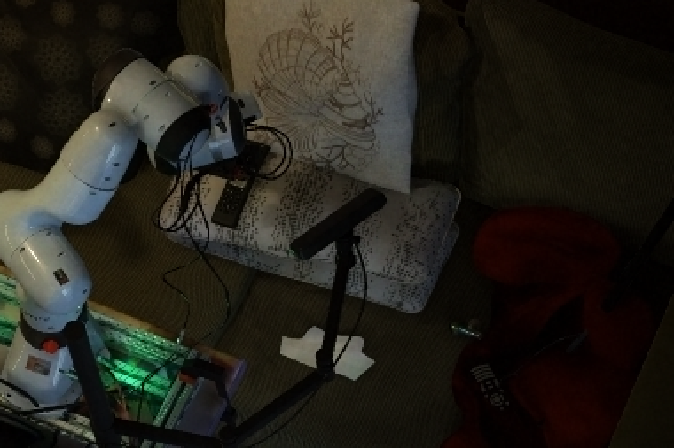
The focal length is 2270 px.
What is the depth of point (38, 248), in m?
3.83
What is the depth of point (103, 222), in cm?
470.4
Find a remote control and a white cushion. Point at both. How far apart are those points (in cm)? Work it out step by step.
Remote control: pixel (508, 404), depth ~ 432.5 cm
White cushion: pixel (298, 64), depth ~ 444.5 cm
Offset in the image plane ~ 76.1 cm
Depth offset = 444.5 - 432.5 = 12.0 cm
Straight-line distance = sqrt(offset in the image plane**2 + depth offset**2) = sqrt(76.1**2 + 12.0**2) = 77.0 cm
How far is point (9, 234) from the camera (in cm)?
385.4
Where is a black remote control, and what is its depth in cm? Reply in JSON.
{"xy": [233, 208], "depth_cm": 451.5}
